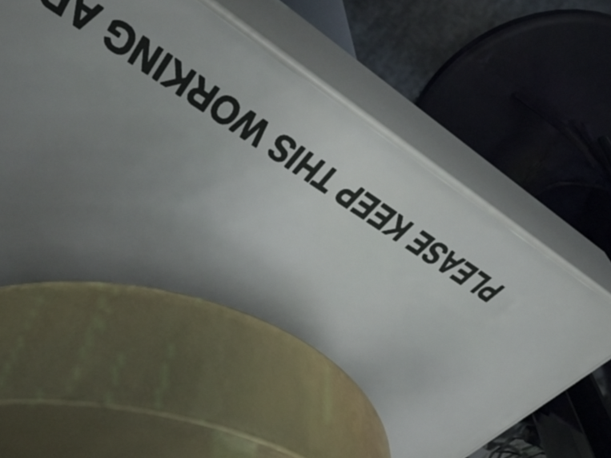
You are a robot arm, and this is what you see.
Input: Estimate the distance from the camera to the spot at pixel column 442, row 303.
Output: ~147 millimeters
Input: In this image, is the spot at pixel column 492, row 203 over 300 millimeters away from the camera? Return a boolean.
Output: false
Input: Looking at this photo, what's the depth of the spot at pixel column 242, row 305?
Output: ~148 millimeters
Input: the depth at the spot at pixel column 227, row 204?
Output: ~132 millimeters
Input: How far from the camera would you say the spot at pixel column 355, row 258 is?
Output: ~140 millimeters
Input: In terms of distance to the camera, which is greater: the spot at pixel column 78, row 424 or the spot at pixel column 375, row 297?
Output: the spot at pixel column 375, row 297
